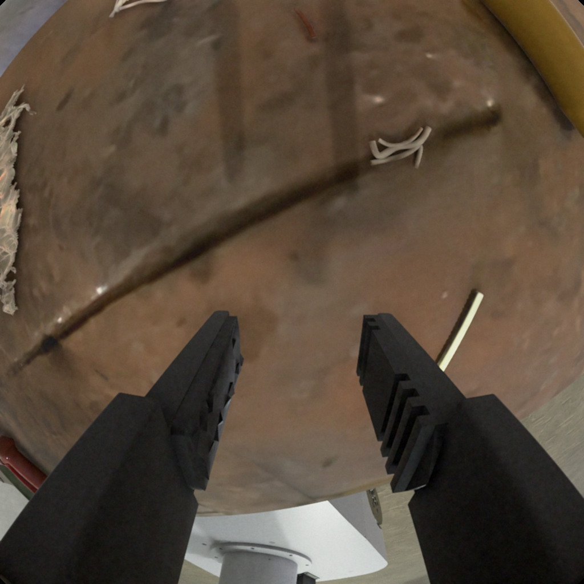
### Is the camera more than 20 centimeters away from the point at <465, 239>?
no

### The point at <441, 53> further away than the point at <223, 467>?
no

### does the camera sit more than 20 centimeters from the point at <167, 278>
no

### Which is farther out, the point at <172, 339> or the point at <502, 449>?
the point at <172, 339>

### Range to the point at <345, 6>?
6.4 centimeters

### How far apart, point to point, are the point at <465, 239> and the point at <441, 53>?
7.2 centimeters

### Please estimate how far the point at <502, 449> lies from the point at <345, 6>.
12.8 centimeters

